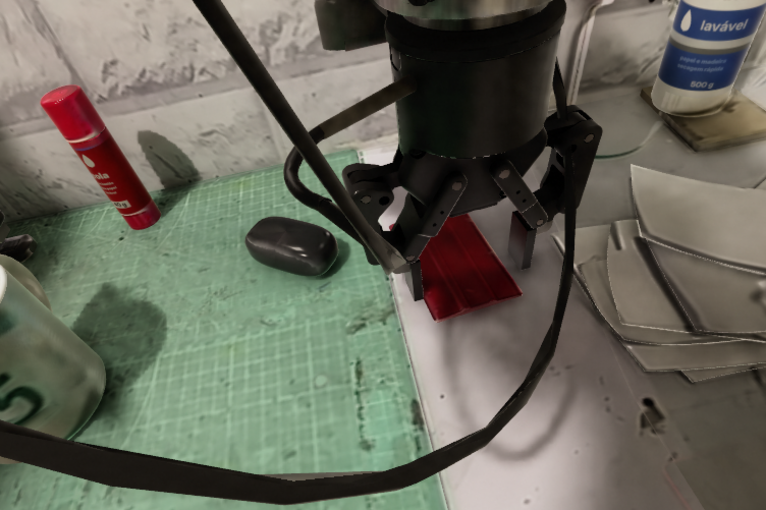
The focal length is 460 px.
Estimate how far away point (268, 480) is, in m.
0.085
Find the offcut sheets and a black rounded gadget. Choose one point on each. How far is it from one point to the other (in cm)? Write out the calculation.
Offcut sheets: at (763, 309), depth ≈ 26.4 cm
Black rounded gadget: at (312, 259), depth ≈ 32.2 cm
Difference across the image ≈ 26.7 cm
Depth difference = 32.2 − 26.4 = 5.8 cm
Distance = √(difference across the image² + depth difference²) = √(26.7² + 5.8²) = 27.3 cm
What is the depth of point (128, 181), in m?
0.383
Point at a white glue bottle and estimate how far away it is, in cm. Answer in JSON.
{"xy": [698, 80], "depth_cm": 37.4}
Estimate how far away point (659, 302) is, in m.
0.281
